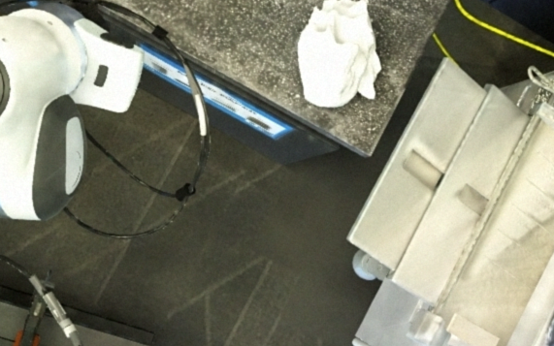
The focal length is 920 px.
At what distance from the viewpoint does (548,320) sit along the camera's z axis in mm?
1286

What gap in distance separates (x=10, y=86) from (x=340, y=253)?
1509mm

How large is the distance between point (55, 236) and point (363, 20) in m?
1.083

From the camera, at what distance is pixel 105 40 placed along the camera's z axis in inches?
33.72

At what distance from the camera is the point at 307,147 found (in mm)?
1627

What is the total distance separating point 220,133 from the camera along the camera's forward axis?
2.144 m

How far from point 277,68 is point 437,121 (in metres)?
0.236

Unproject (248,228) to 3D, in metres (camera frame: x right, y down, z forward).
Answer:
(-0.065, 0.128, 2.143)

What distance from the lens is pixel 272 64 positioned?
1.292 meters

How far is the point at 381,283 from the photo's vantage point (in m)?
2.185

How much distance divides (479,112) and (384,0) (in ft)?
0.700

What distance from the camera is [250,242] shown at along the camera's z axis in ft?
7.028

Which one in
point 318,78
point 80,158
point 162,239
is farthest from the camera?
point 162,239

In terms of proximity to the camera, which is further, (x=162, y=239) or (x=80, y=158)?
(x=162, y=239)

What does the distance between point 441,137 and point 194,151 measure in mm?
951

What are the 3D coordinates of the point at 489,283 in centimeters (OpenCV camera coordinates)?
(31.7, 16.5, 136.1)

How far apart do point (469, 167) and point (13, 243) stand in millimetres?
1149

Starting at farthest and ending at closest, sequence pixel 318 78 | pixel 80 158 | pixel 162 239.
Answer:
pixel 162 239
pixel 318 78
pixel 80 158

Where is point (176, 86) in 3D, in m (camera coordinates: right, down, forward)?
(-0.189, -0.163, 1.741)

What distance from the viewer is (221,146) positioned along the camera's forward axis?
2.143m

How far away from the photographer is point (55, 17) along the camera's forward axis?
835mm
